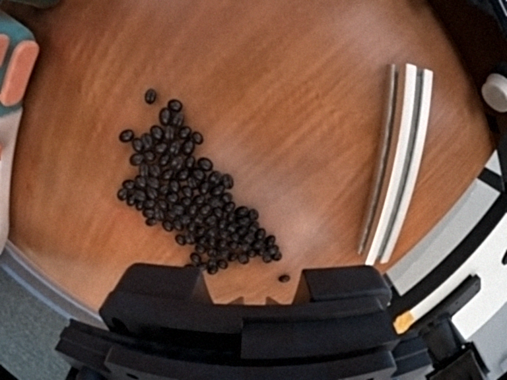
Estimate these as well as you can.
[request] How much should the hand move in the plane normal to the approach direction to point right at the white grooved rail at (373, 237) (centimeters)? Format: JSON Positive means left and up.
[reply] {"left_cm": -7.9, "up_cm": 4.7}
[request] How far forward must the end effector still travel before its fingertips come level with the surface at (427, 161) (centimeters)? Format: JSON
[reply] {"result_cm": 2.9}
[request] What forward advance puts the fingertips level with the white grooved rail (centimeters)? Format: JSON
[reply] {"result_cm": 0.8}
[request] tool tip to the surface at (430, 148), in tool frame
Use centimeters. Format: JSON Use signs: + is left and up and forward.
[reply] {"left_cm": -12.7, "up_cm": 10.6, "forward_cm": 2.8}
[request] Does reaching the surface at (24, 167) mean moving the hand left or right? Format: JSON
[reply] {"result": "left"}
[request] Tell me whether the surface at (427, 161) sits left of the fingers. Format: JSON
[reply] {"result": false}
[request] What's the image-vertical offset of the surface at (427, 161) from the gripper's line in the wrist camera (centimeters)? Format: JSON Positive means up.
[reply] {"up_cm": 9.6}
